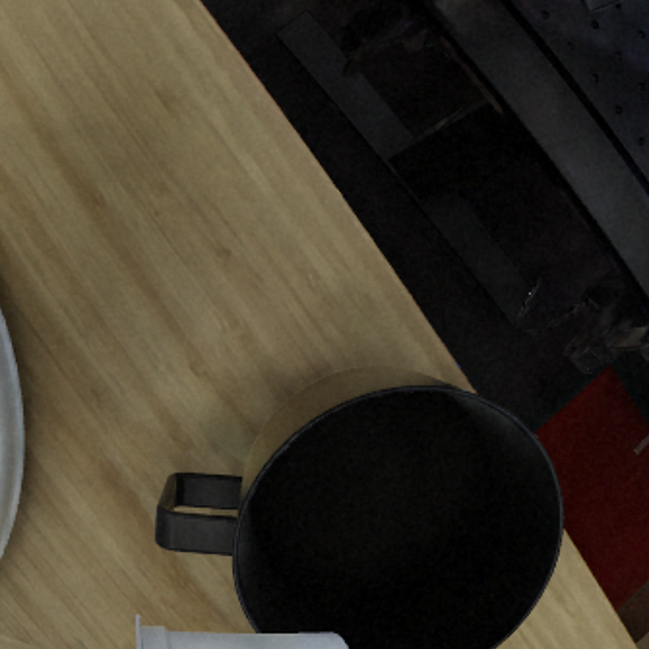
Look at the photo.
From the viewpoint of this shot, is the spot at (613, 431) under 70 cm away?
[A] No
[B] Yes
[A]
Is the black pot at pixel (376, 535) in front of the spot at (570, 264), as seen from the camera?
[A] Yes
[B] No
[A]
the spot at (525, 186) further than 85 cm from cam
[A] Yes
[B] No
[A]
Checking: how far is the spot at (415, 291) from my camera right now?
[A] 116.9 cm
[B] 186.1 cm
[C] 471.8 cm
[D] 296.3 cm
[A]
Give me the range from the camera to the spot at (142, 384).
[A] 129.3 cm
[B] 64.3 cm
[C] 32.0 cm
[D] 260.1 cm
[C]
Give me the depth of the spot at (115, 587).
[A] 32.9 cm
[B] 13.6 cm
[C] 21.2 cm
[A]
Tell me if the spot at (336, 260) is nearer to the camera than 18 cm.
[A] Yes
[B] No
[B]
